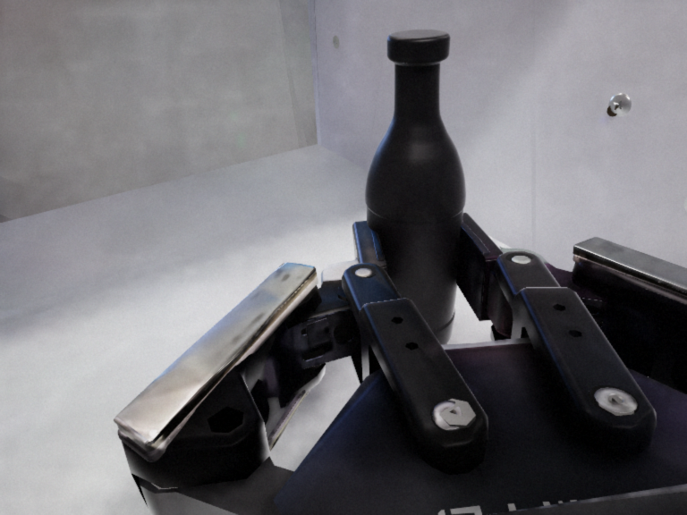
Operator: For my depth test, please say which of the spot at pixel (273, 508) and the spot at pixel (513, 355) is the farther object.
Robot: The spot at pixel (513, 355)
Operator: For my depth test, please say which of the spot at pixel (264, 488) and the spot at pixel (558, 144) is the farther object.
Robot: The spot at pixel (558, 144)
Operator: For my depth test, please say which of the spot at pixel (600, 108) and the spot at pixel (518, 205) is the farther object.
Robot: The spot at pixel (518, 205)
